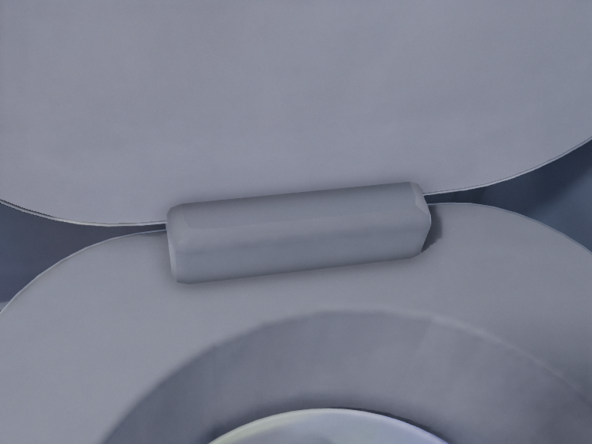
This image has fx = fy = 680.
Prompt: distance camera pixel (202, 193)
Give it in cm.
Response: About 25.5 cm.

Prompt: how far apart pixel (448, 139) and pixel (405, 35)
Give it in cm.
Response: ~6.0 cm

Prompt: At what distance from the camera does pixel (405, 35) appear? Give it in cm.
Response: The depth is 21.1 cm.

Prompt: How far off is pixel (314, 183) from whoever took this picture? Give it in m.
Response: 0.264 m.

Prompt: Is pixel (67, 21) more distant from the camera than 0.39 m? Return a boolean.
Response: false

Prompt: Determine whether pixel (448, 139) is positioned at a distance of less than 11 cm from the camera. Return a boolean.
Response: false

